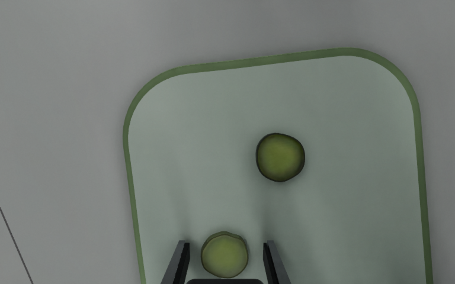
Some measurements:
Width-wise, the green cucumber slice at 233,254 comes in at 3.2 cm.
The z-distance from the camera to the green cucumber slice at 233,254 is 15.2 cm.
